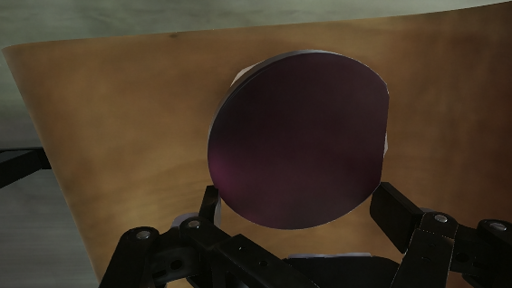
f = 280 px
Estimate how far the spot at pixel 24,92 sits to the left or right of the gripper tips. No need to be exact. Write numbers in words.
twenty-one centimetres to the left

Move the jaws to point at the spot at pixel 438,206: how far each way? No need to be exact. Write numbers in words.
fourteen centimetres to the right, four centimetres down

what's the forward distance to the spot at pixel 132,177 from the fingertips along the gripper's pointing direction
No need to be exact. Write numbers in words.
seven centimetres

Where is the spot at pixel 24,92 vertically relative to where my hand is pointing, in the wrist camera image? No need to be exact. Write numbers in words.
five centimetres up

